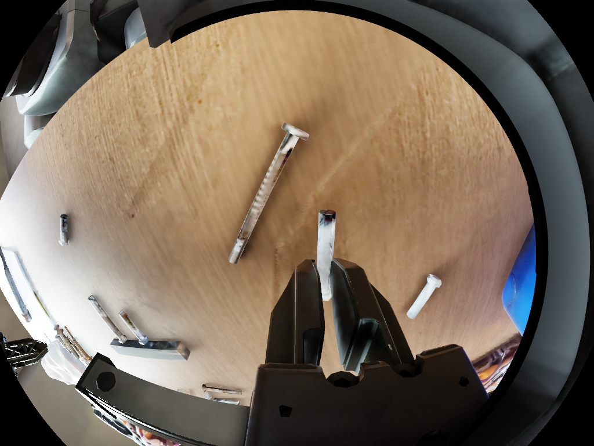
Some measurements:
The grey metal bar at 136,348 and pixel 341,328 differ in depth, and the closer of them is pixel 341,328.
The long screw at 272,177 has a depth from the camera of 10.1 cm.
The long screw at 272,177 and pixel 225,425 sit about 9.4 cm from each other.
